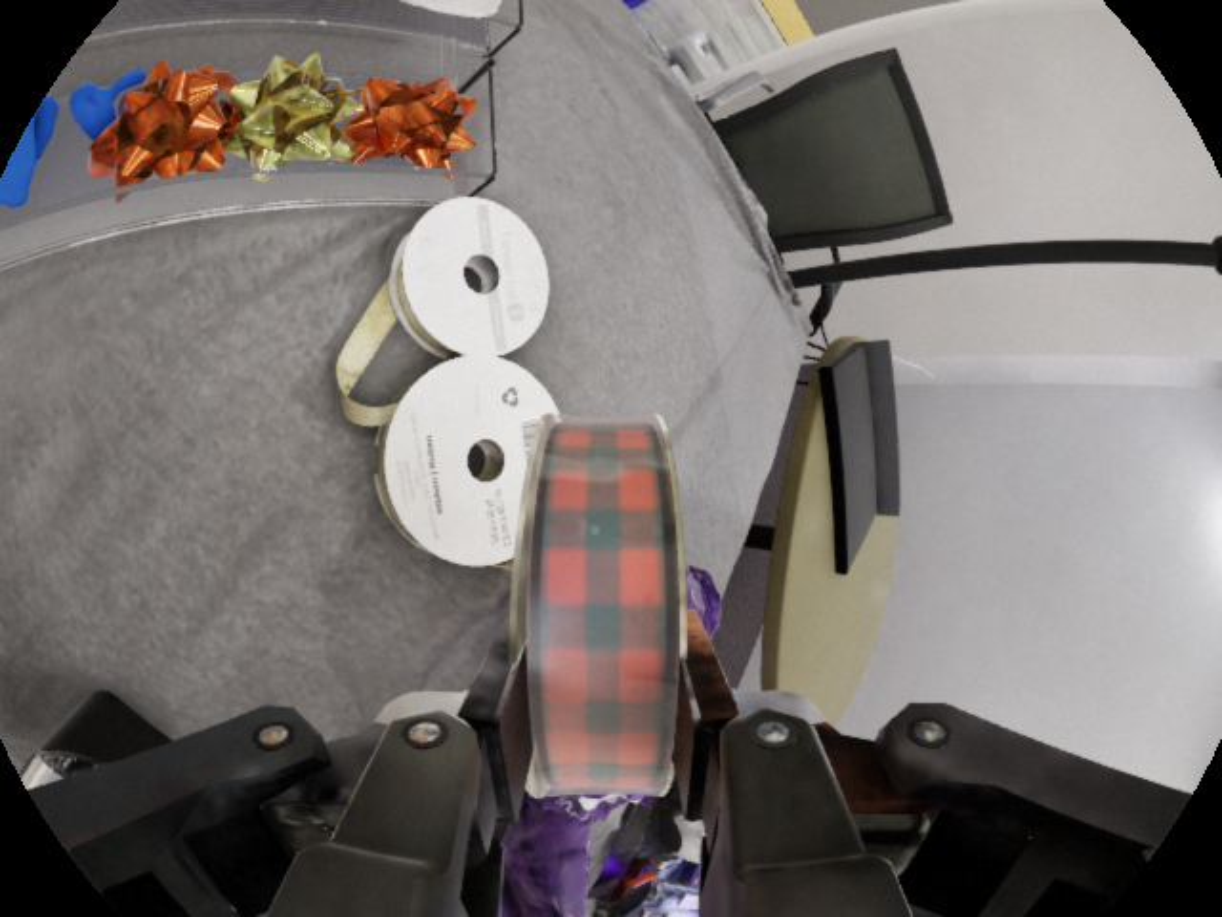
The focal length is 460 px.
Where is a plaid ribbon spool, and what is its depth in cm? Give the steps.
Location: (611, 671)
Edges: (510, 605), (686, 605)
Span in pixels = 686 − 510 = 176 px
Real span ≈ 2.8 cm
Depth = focal length × real span ÷ span in pixels = 460 × 2.8 ÷ 176 = 7.3 cm
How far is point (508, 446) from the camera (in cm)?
22.1
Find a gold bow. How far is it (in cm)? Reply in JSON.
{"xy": [294, 109], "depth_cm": 12.1}
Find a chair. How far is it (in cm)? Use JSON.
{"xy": [820, 167], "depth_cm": 85.7}
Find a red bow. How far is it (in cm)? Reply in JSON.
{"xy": [214, 127], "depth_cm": 9.6}
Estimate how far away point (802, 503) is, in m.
0.594
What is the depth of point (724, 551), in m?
0.407
